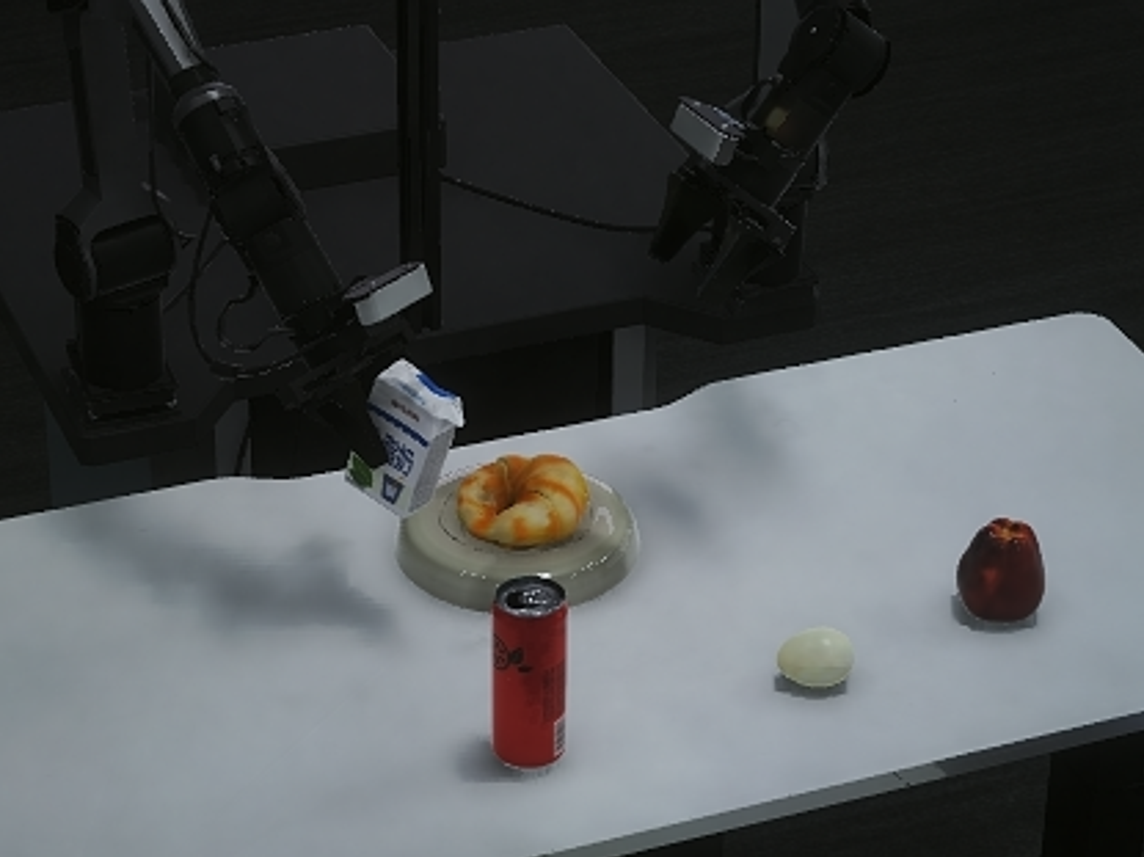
1. Let me know the length of the red soda can at 522,648. In meters, please. Digits only.
0.15
2. Would a ruler show the red soda can at 522,648 as wider than 0.04 m?
yes
3. Tell me if the dark red apple at 999,569 would slide into a 0.05 m opening without touching the sides.
no
4. The dark red apple at 999,569 to the red soda can at 522,648, how far in meters? Digits only.
0.44
5. What distance is the dark red apple at 999,569 from the camera at in meters? Digits only.
2.89
